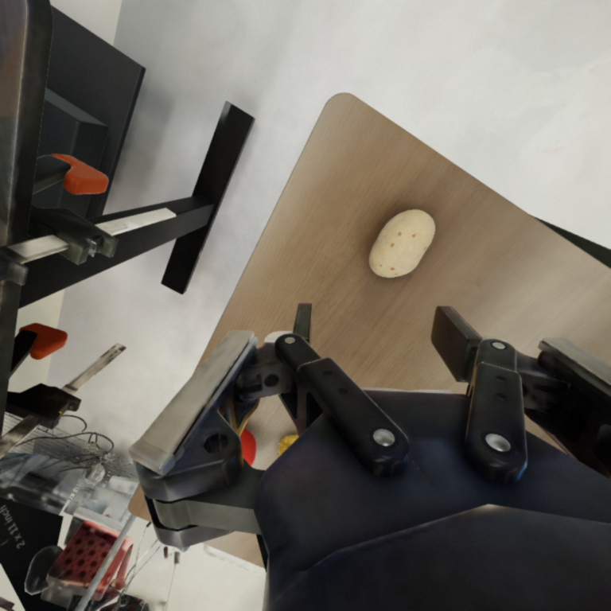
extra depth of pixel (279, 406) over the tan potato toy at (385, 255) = 11 cm.
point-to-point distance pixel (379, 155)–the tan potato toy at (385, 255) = 8 cm.
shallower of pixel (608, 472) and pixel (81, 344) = Pixel (608, 472).
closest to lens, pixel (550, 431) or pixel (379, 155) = Pixel (550, 431).
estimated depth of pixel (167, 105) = 86 cm.
